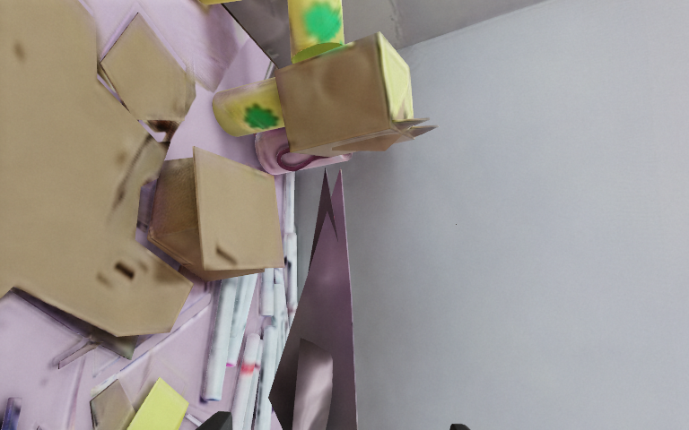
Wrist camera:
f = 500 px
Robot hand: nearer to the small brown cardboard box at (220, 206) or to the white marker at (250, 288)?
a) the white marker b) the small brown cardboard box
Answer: b)
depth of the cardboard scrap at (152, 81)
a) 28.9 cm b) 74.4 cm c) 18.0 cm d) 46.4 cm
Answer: d)
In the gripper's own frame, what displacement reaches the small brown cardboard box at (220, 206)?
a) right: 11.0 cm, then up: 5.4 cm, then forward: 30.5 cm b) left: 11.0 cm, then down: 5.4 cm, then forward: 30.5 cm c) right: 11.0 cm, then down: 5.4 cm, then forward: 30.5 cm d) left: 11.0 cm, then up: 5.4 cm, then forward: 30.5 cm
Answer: b)
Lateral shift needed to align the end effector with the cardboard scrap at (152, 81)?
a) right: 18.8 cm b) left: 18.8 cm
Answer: b)
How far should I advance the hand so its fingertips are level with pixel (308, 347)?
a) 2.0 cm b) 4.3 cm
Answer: a)
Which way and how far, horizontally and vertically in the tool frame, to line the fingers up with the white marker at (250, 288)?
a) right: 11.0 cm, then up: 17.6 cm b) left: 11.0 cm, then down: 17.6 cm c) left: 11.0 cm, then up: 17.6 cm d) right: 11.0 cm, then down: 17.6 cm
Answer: b)
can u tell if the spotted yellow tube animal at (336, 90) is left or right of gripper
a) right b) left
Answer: b)
